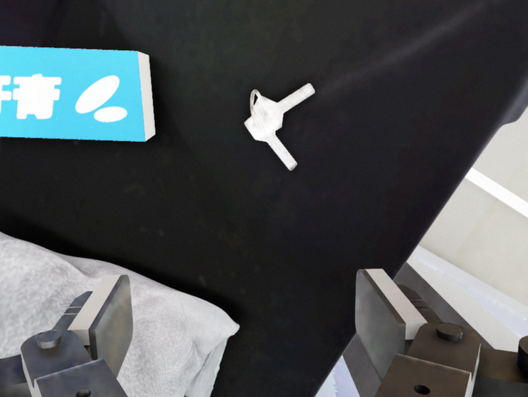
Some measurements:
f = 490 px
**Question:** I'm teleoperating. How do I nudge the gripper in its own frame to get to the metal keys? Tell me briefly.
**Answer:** It's 0.7 inches right, 1.7 inches up and 7.1 inches forward.

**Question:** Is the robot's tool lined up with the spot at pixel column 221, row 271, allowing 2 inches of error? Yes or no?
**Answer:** no

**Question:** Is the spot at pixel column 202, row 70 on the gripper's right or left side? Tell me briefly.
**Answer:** Looks like left.

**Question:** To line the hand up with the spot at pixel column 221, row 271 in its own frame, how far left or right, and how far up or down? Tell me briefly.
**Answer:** Move the gripper 0.4 inches left and 2.5 inches down.

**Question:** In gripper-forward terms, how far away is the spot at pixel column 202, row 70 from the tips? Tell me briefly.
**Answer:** 7.3 inches more.

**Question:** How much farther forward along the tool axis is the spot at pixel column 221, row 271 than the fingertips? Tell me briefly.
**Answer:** 7.3 inches.

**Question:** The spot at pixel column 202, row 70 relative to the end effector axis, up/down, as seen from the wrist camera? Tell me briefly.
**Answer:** About 2.9 inches up.

